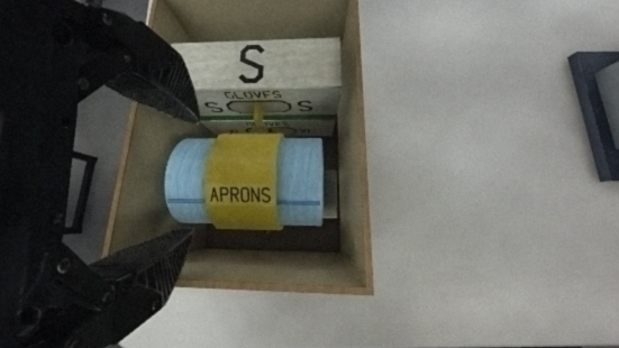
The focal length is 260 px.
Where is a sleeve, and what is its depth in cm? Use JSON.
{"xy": [252, 195], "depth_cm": 16.9}
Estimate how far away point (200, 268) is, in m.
0.184
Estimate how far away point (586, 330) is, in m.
0.253
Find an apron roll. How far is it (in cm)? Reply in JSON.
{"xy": [303, 211], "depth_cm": 17.5}
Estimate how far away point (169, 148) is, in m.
0.225
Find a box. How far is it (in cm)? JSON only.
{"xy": [303, 80], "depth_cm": 19.4}
